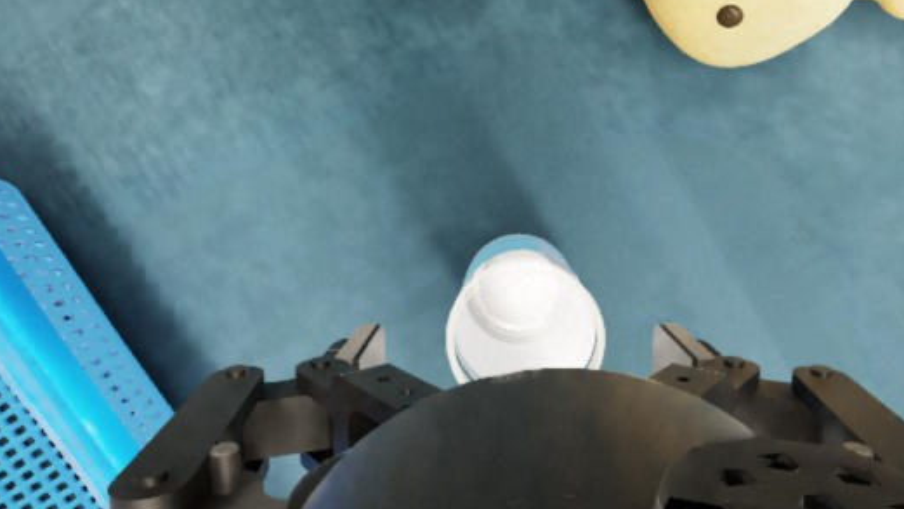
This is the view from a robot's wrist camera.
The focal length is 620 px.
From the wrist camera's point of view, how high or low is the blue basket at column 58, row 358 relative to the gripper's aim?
down by 1.1 centimeters
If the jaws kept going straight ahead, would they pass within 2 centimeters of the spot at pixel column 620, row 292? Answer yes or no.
no
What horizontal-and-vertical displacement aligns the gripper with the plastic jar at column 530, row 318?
right by 0.5 centimeters, then up by 0.3 centimeters
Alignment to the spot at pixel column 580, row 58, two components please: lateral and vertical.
right by 3.4 centimeters, then up by 10.9 centimeters
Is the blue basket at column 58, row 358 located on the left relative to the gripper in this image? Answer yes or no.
yes
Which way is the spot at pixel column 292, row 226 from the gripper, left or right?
left
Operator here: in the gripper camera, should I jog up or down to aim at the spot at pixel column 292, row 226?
up
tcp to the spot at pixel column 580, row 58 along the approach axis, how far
11.8 centimeters
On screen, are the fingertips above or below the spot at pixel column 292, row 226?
below
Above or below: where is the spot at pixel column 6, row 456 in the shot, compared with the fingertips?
below
